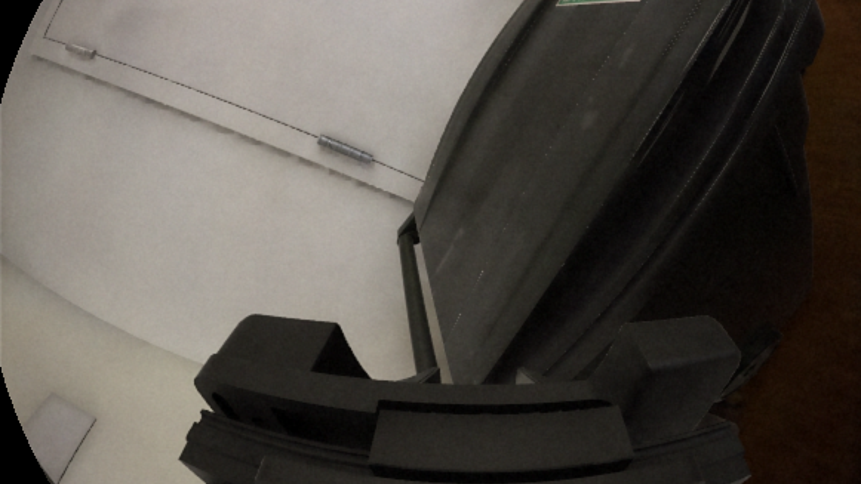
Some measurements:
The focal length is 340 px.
### Say whether the surface at (x=669, y=28) is less than 5 inches from the pincer tips. (Y/N)
N

### Approach-axis distance from fingertips to the surface at (x=541, y=42), please. Give it in inches. Digits only.
14.1

### Should the hand be moved left or right to match up with the surface at (x=541, y=42)?
right

